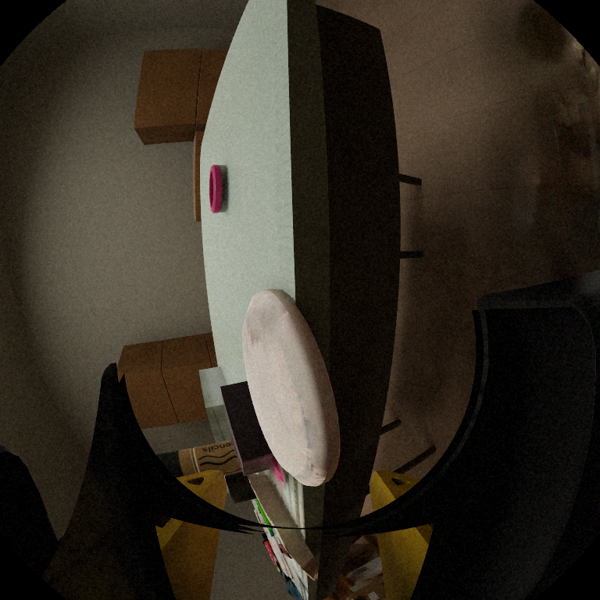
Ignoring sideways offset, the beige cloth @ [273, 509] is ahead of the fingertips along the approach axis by nine centimetres.
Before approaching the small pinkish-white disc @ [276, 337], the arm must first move one centimetre left and five centimetres up.
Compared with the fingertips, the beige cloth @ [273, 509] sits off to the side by three centimetres left.
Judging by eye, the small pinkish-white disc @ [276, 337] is eleven centimetres from the camera.
